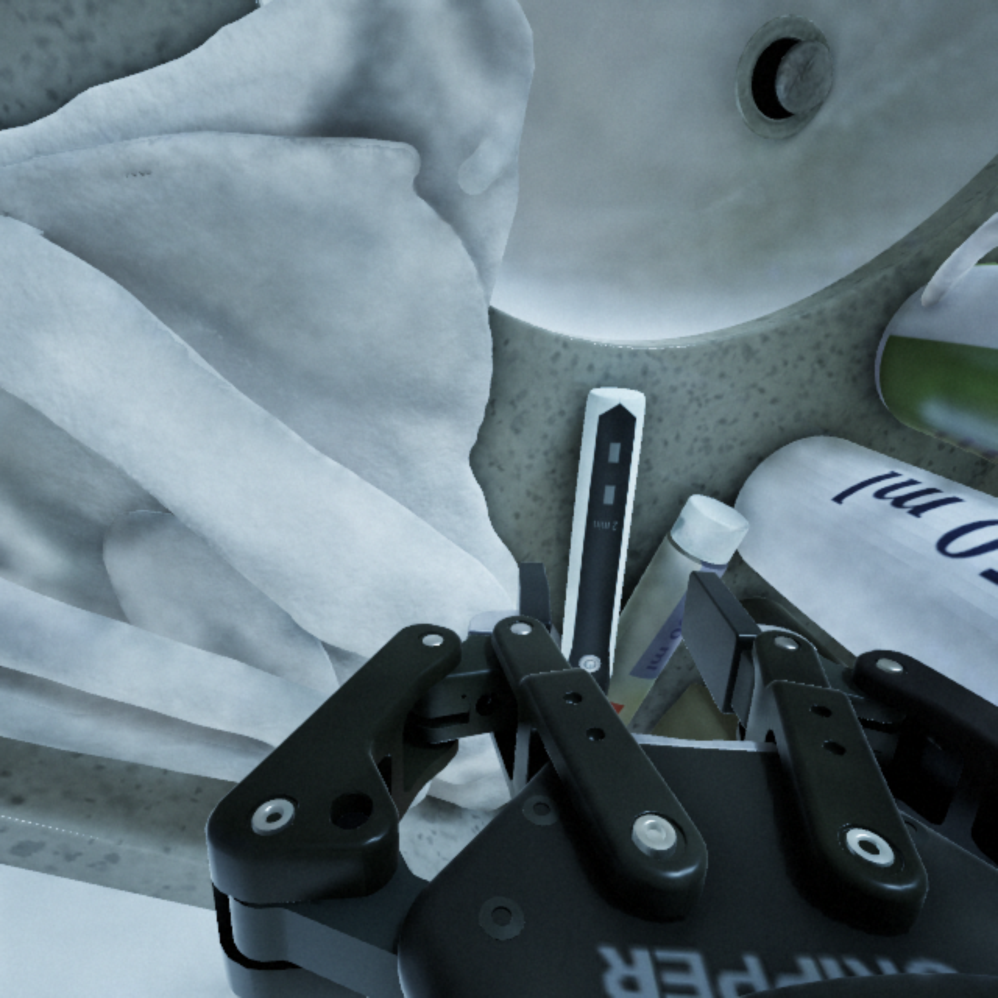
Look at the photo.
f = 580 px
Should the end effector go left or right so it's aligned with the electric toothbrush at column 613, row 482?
right
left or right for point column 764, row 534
right
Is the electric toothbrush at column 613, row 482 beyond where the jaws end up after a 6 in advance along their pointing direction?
no
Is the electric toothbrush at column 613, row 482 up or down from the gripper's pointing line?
up
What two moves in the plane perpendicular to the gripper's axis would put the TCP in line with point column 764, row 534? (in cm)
right: 8.1, down: 1.2
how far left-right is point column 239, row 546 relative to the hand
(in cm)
left: 11.5
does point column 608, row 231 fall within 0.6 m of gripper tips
yes
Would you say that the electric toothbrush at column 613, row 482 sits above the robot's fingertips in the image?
yes
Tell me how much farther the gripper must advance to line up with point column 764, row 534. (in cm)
8.5
